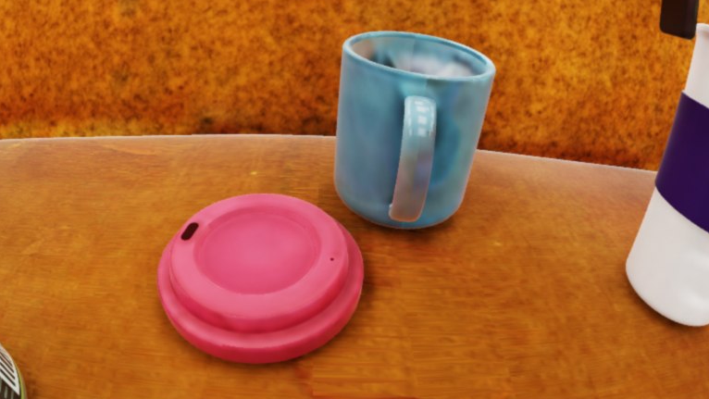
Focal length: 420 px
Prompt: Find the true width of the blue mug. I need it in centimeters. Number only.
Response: 7.2

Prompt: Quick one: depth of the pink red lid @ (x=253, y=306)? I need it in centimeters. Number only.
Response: 15.2

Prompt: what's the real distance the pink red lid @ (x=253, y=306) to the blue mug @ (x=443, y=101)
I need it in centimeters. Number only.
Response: 11.7

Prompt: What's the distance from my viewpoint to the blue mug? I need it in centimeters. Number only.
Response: 18.1

